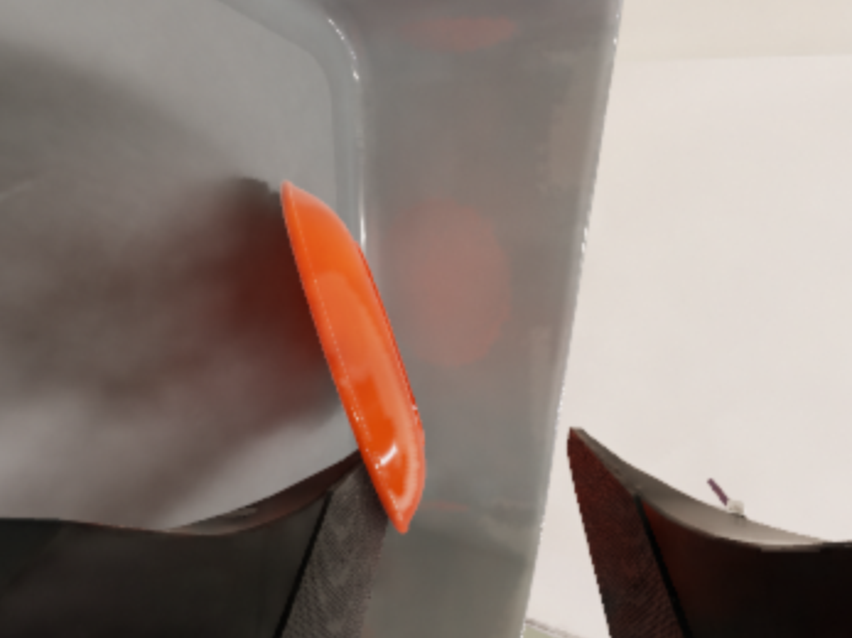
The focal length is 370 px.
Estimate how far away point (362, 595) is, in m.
0.11
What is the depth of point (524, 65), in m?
0.20
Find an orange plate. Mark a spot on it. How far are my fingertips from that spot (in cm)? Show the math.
Where the fingertips would meet: pixel (484, 426), depth ≈ 14.0 cm
Orange plate: pixel (362, 388), depth ≈ 10.0 cm
Ahead = object depth - fingertip depth = 10.0 - 14.0 = -4.0 cm
Right of the fingertips ≈ -3.6 cm
Down from the fingertips ≈ -2.0 cm
Distance = √(ahead² + right² + down²) = √((-4.0)² + (-3.6)² + (-2.0)²) = 5.7 cm
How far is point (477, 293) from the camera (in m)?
0.25
